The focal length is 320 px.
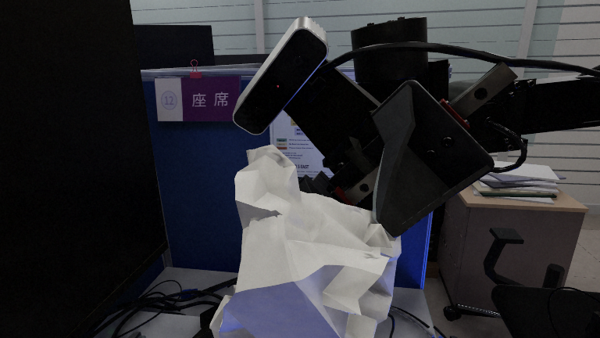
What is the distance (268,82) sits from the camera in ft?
0.614

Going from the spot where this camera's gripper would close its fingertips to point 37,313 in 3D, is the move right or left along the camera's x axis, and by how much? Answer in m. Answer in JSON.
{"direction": "left", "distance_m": 0.242}

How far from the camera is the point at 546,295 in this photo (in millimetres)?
1024

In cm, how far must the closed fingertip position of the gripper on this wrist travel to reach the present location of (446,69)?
23.8

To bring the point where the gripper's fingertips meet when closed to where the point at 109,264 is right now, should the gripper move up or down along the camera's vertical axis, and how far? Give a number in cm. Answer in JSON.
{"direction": "down", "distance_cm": 6.0}

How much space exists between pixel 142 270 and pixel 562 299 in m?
1.203

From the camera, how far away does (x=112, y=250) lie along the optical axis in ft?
1.292

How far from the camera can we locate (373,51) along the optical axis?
0.565 ft

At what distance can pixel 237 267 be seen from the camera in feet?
2.489

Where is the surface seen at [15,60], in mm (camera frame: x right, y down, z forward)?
(-236, -90, 269)

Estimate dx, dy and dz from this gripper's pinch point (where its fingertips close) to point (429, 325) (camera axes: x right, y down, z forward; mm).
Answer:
(242, 237, 503)

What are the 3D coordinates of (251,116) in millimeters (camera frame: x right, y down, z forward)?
(-30, -32, 202)

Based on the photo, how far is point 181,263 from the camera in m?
0.782

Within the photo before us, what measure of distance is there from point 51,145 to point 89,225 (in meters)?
0.098

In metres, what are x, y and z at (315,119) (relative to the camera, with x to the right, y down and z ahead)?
(0.010, -0.033, 0.218)

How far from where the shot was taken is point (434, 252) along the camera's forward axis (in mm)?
1847

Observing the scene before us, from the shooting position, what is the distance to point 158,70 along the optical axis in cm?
63.7

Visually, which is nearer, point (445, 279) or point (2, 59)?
point (2, 59)

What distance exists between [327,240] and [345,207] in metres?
0.026

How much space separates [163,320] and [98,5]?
1.581ft

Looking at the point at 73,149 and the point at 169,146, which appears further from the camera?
the point at 169,146

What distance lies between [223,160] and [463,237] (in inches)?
48.31

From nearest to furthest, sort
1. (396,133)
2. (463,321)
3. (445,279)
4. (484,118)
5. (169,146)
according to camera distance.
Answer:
(396,133)
(484,118)
(169,146)
(463,321)
(445,279)

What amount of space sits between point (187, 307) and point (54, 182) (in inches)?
16.93

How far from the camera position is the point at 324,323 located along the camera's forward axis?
87 millimetres

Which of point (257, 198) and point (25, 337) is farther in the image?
point (25, 337)

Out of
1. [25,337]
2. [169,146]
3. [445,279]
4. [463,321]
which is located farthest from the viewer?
[445,279]
